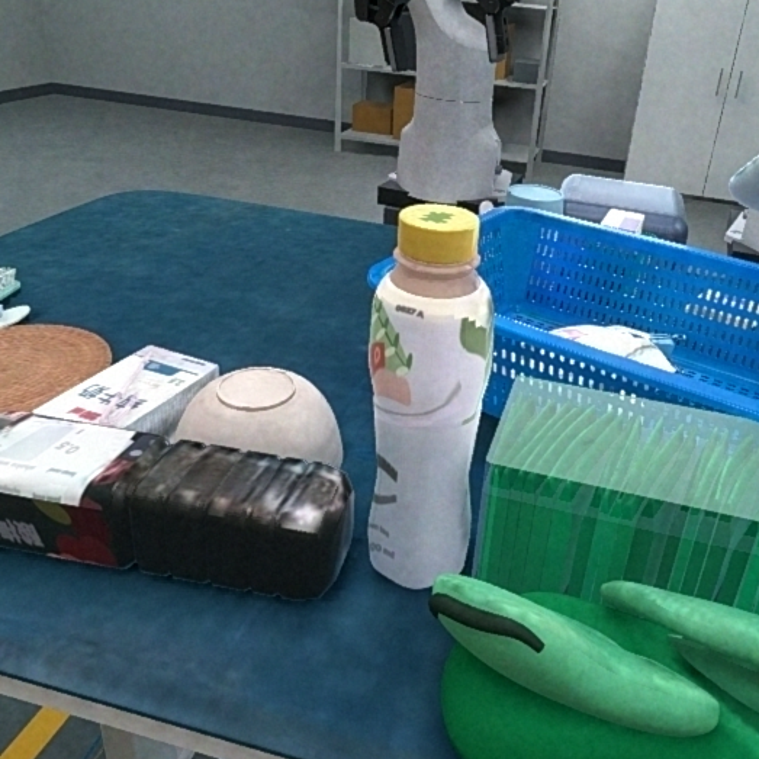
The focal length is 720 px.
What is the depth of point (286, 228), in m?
0.934
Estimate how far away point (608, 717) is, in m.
0.304
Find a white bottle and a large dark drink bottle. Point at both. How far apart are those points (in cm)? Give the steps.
White bottle: at (431, 360), depth ≈ 34.6 cm
Large dark drink bottle: at (96, 511), depth ≈ 38.6 cm
Offset in the image plane ≈ 19.9 cm
Depth offset = 38.6 - 34.6 = 4.0 cm
Straight-line distance = sqrt(offset in the image plane^2 + depth offset^2) = sqrt(19.9^2 + 4.0^2) = 20.3 cm
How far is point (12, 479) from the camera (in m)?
0.387
